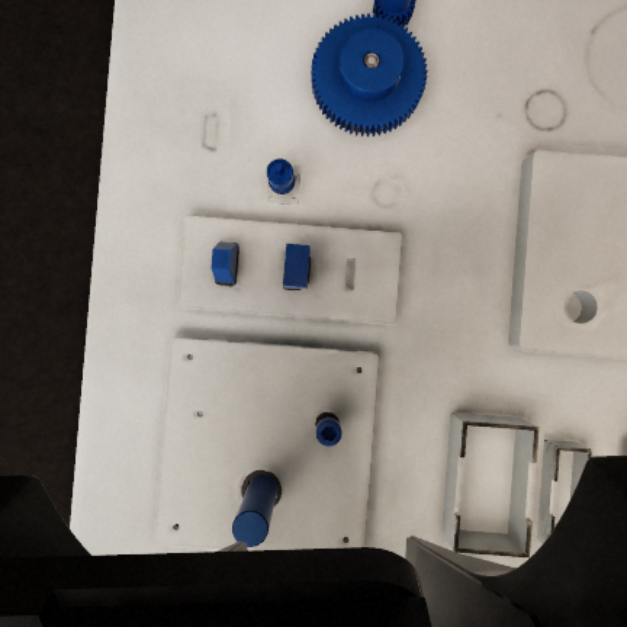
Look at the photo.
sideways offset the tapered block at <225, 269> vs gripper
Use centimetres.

left 4.8

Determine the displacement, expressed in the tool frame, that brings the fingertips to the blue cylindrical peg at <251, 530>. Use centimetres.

left 3.2, down 3.2 and forward 3.7

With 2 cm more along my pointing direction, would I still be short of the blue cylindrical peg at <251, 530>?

yes

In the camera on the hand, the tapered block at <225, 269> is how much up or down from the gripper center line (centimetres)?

up 6.6

